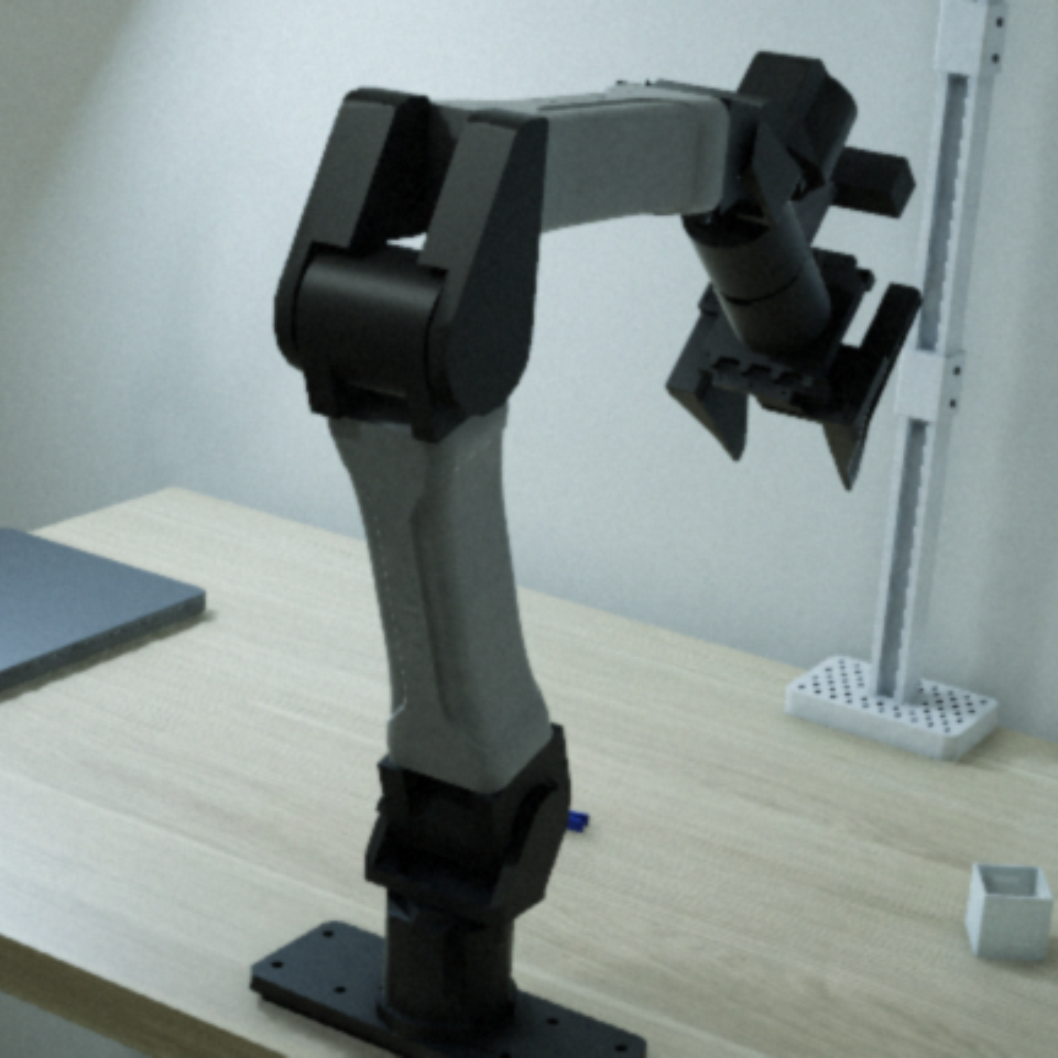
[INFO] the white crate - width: 0.05 m
